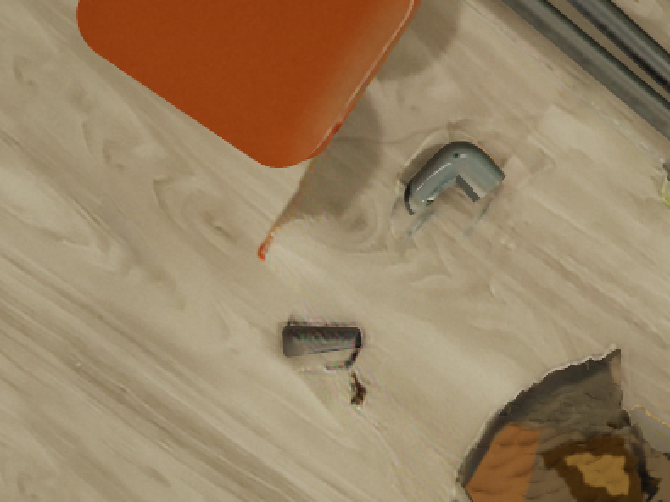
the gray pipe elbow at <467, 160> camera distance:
1.2m.
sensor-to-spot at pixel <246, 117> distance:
1.0m.
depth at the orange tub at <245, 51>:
1.0m.
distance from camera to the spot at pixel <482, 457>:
1.3m.
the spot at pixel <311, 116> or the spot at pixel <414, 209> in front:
The spot at pixel <311, 116>.
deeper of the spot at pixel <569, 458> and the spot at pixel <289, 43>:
The spot at pixel <569, 458>.
